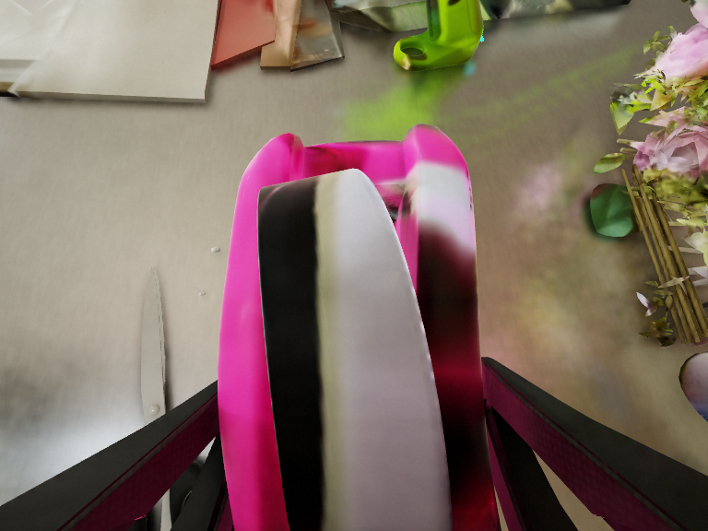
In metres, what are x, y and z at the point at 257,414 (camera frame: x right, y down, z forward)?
(-0.022, 0.034, 0.067)

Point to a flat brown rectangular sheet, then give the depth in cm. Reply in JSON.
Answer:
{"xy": [308, 42], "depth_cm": 33.2}

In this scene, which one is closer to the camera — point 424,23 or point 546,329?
point 546,329

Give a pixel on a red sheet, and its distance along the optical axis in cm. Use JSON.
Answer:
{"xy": [243, 36], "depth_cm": 32.6}

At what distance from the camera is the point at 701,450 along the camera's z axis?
0.214 m

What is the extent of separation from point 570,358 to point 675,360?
0.281 feet

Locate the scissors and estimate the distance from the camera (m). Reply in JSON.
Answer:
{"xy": [156, 403], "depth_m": 0.205}

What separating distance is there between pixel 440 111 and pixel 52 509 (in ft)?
1.179

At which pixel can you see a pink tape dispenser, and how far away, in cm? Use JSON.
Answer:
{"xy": [312, 435], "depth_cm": 3.5}

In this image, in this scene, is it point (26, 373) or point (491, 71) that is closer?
point (26, 373)

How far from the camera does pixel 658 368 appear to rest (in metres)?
0.232

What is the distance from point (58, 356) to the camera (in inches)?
8.54

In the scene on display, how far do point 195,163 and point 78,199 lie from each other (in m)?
0.102

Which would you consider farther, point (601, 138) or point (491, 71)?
point (491, 71)

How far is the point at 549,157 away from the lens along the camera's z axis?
297 millimetres

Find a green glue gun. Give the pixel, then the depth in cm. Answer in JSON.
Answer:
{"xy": [459, 46], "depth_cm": 31.7}

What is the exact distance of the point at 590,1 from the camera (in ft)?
1.211

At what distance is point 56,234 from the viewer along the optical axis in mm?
248

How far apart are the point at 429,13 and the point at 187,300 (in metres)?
0.360

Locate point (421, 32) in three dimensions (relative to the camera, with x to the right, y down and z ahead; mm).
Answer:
(80, -276, 351)

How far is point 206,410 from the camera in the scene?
68 millimetres

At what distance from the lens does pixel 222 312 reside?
72 millimetres

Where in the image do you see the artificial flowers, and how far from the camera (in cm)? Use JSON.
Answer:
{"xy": [677, 173], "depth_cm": 23.8}
